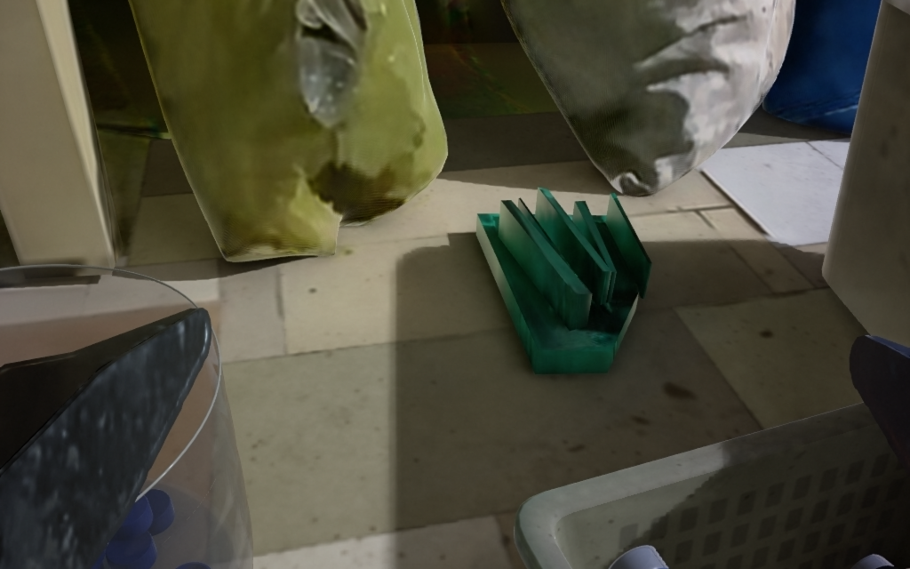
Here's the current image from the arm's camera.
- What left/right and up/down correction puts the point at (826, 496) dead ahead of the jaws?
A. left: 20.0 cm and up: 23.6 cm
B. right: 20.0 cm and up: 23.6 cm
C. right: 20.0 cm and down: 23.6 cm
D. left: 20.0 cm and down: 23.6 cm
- C.
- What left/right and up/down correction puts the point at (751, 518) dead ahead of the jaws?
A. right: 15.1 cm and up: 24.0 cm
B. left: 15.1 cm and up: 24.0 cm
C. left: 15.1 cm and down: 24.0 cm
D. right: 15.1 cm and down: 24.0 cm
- D.
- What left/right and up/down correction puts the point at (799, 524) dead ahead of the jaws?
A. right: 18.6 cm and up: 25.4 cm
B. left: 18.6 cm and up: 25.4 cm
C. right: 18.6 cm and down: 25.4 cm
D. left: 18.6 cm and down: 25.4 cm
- C.
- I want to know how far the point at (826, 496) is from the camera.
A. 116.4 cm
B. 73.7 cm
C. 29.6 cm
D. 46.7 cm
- D.
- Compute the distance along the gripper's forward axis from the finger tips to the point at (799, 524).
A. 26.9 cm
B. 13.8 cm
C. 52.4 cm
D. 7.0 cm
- A.
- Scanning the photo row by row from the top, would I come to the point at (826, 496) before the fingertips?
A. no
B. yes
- A.
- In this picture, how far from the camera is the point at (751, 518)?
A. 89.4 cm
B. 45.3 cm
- B.
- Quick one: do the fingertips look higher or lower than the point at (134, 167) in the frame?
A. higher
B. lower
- B.
